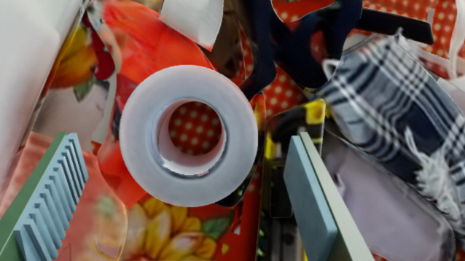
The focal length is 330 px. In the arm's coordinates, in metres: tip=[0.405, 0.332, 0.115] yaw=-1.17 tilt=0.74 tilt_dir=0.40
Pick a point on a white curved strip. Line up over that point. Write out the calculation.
White curved strip: at (455, 82)
Spot straight below the gripper: (188, 158)
Error right in the image ≈ 0.157 m
Error up in the image ≈ 0.043 m
Image right, in the arm's axes = (cos(yaw), sin(yaw)) = (cos(-1.17), sin(-1.17)) = (0.390, -0.921)
Image up, in the arm's axes = (-sin(yaw), cos(yaw)) = (0.921, 0.390)
Move = error right × image right + error up × image up = 0.157 × (0.390, -0.921) + 0.043 × (0.921, 0.390) = (0.101, -0.128) m
Goal = tip + move = (0.405, 0.332) + (0.101, -0.128) = (0.506, 0.204) m
Distance to move = √(0.101² + (-0.128)²) = 0.163 m
Lined up already (within 0.02 m)? 0.163 ≥ 0.02, so no
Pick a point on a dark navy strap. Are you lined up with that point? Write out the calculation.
Dark navy strap: at (318, 38)
Spot straight below the gripper: (188, 158)
Error right in the image ≈ 0.077 m
Error up in the image ≈ 0.069 m
Image right, in the arm's axes = (cos(yaw), sin(yaw)) = (cos(-1.17), sin(-1.17)) = (0.390, -0.921)
Image up, in the arm's axes = (-sin(yaw), cos(yaw)) = (0.921, 0.390)
Move = error right × image right + error up × image up = 0.077 × (0.390, -0.921) + 0.069 × (0.921, 0.390) = (0.094, -0.044) m
Goal = tip + move = (0.405, 0.332) + (0.094, -0.044) = (0.499, 0.288) m
Distance to move = √(0.094² + (-0.044)²) = 0.104 m
Lined up (within 0.02 m)? 0.104 ≥ 0.02, so no
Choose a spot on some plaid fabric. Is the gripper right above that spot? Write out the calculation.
Plaid fabric: at (427, 138)
Spot straight below the gripper: (188, 158)
Error right in the image ≈ 0.135 m
Error up in the image ≈ 0.010 m
Image right, in the arm's axes = (cos(yaw), sin(yaw)) = (cos(-1.17), sin(-1.17)) = (0.390, -0.921)
Image up, in the arm's axes = (-sin(yaw), cos(yaw)) = (0.921, 0.390)
Move = error right × image right + error up × image up = 0.135 × (0.390, -0.921) + 0.010 × (0.921, 0.390) = (0.062, -0.120) m
Goal = tip + move = (0.405, 0.332) + (0.062, -0.120) = (0.467, 0.212) m
Distance to move = √(0.062² + (-0.120)²) = 0.135 m
Lined up (within 0.02 m)? 0.135 ≥ 0.02, so no
